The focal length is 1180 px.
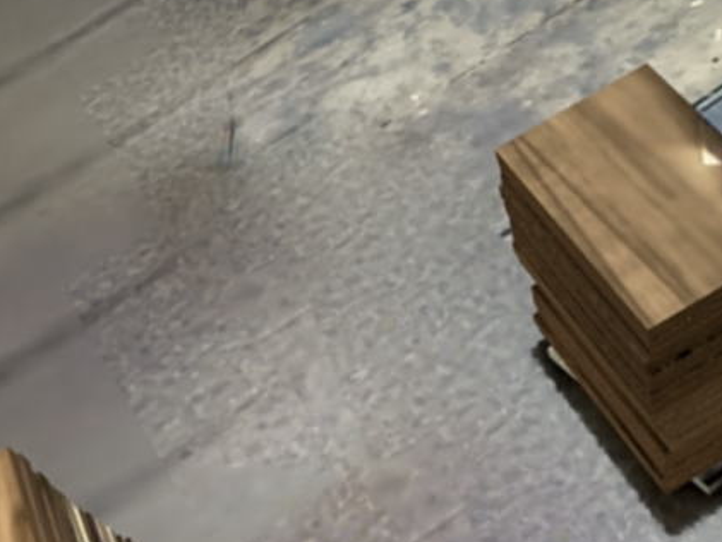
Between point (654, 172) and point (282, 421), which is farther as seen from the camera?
point (282, 421)

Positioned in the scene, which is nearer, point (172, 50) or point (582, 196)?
point (582, 196)

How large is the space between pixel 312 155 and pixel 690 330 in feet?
1.663

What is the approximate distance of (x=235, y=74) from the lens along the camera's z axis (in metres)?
1.178

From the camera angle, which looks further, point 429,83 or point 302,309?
point 429,83

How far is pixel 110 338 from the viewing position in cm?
102.1

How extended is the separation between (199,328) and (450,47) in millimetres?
361

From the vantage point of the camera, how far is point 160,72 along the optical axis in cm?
120.9

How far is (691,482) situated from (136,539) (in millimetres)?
414

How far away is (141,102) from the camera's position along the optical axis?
3.904ft

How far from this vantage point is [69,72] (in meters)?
1.246

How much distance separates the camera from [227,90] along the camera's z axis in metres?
1.168

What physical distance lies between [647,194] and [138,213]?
556 millimetres

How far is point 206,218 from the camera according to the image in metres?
1.075

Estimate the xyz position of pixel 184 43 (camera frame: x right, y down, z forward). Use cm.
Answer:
(-18.1, -23.2, 122.6)

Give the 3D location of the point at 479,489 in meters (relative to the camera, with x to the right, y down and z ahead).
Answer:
(0.085, 0.158, 0.849)

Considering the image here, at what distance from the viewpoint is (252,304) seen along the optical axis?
39.48 inches

